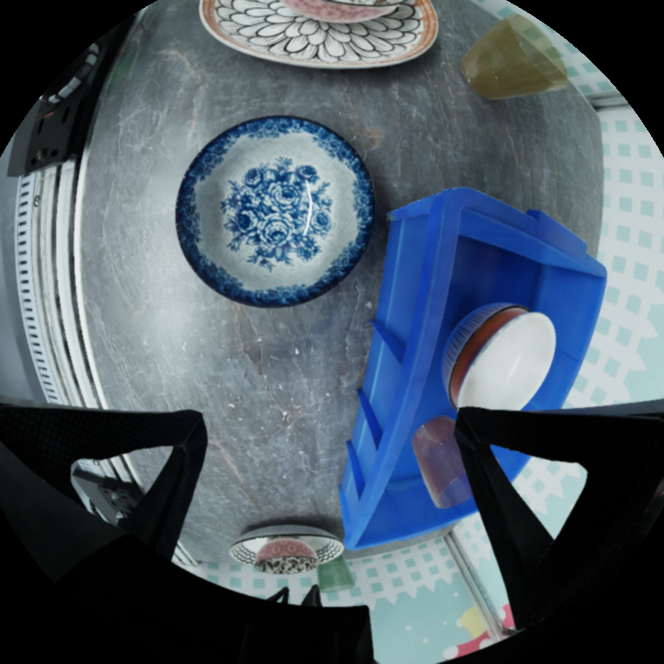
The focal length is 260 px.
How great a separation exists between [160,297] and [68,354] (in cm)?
16.5

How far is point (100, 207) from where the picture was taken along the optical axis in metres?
0.14

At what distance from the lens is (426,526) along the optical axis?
0.832 ft

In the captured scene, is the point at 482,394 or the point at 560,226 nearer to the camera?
the point at 560,226

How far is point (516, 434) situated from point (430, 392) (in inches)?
9.01

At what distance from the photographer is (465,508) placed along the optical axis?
0.28m

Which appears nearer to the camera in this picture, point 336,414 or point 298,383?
point 298,383

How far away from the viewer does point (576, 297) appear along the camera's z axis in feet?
0.63

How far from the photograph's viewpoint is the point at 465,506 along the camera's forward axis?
10.97 inches

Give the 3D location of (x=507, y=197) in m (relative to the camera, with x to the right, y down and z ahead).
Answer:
(0.190, -0.146, 0.208)

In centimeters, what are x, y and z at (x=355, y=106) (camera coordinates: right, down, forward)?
(2.0, -18.6, 15.5)

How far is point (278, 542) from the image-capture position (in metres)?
0.32

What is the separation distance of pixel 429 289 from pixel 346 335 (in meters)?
0.12

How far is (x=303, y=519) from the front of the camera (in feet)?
1.13

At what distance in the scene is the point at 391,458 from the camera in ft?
0.53

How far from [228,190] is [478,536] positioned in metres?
0.89

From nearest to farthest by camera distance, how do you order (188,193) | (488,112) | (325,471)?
(188,193), (488,112), (325,471)
